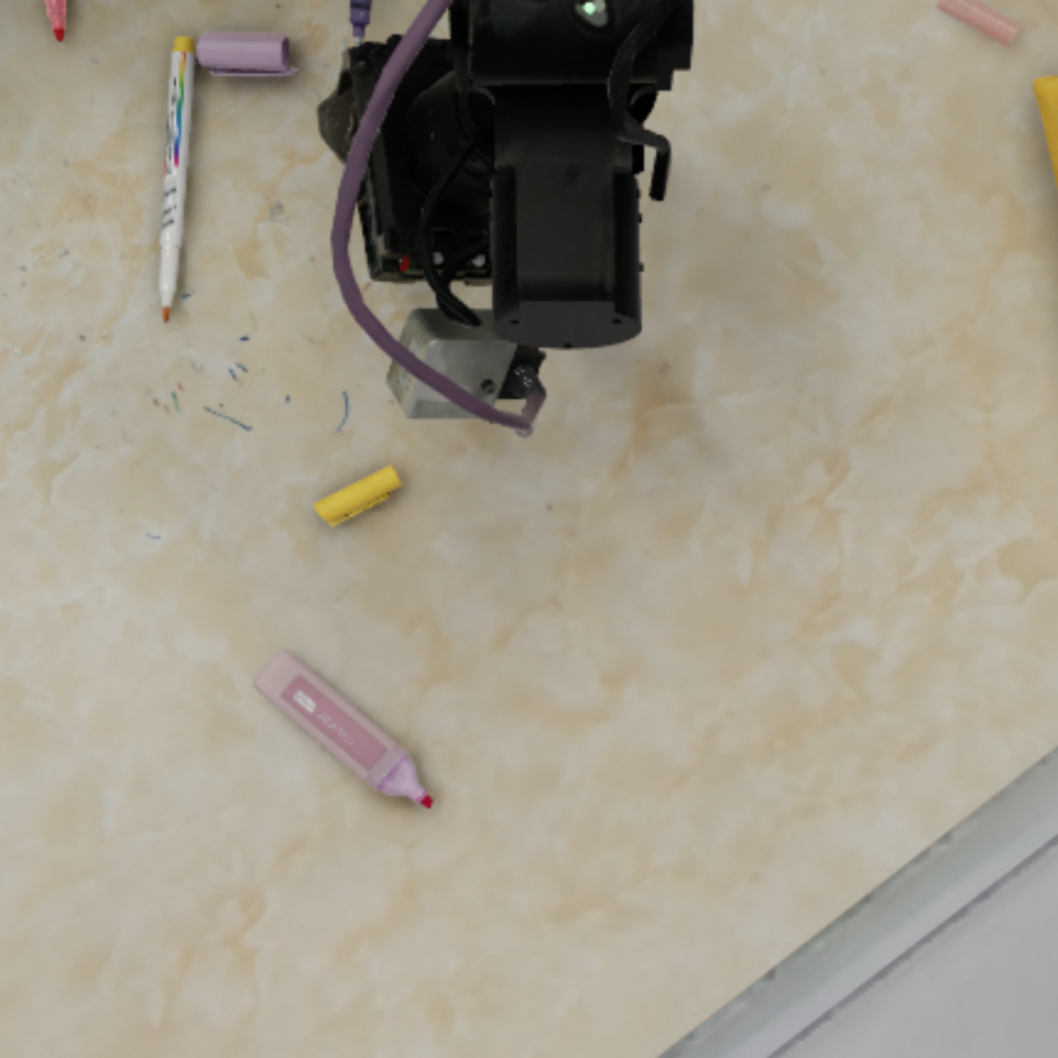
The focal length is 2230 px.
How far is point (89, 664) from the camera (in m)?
1.061
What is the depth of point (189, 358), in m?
1.068
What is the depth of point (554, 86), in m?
0.821
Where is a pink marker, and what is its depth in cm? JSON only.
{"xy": [314, 691], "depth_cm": 105.4}
